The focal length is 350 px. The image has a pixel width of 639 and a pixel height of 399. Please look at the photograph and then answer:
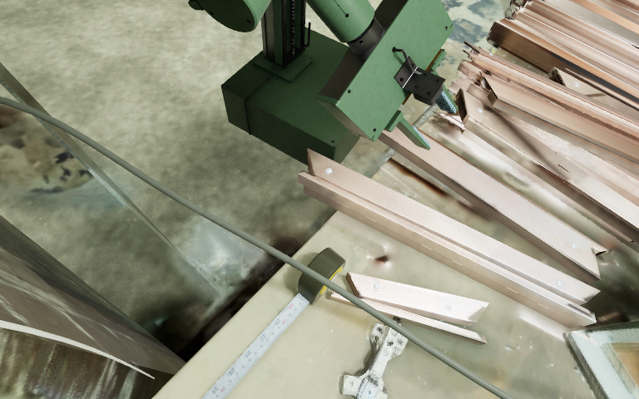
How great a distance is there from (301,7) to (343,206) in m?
1.012

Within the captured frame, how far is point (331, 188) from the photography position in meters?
0.507

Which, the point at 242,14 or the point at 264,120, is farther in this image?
the point at 264,120

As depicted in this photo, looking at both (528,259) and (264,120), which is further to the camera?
(264,120)

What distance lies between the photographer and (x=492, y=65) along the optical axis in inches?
23.51

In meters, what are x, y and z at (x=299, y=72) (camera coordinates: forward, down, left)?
(1.386, -0.497, 0.080)

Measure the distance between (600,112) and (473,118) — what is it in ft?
0.616

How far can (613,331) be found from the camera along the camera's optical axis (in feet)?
1.501

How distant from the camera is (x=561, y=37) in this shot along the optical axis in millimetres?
738

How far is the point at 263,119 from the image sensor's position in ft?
4.392

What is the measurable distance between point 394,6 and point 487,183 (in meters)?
0.322

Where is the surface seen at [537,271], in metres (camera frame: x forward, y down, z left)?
(0.460, 0.094, -0.284)

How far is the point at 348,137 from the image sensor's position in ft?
4.323

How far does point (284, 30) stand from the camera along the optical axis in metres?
1.219

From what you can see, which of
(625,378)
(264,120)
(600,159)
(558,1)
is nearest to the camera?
(625,378)

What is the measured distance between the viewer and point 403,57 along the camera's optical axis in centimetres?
36.8

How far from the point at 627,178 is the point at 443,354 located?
49.2 cm
